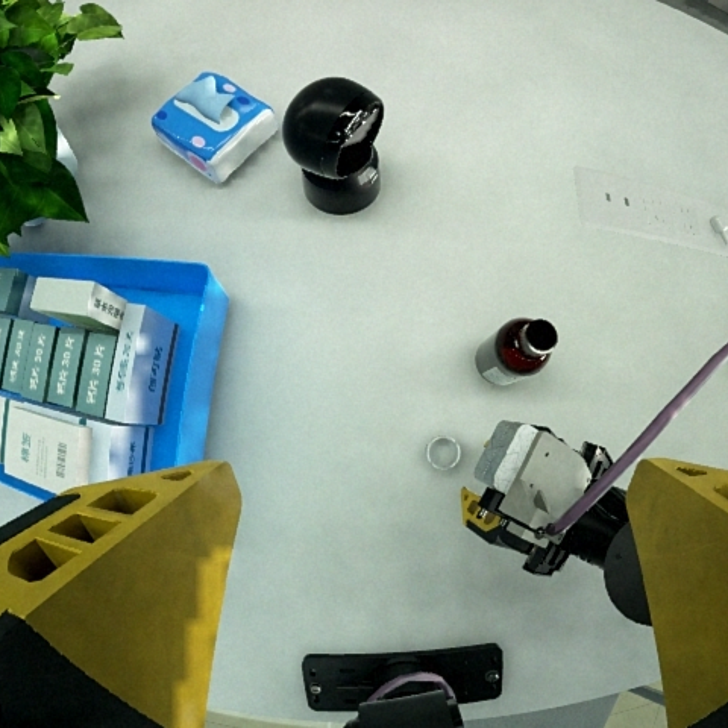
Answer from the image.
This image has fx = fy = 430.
If you want to line up with the black rounded gadget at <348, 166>, is it a left or a right move?
=> Left
Is the teal medicine box at <96, 346> inside 20 cm of the manipulator's finger tips? True or false?
=> False
Is the dark brown medicine bottle at <496, 360> left or right of the gripper, and by how much?
=> 5.8 cm to the right
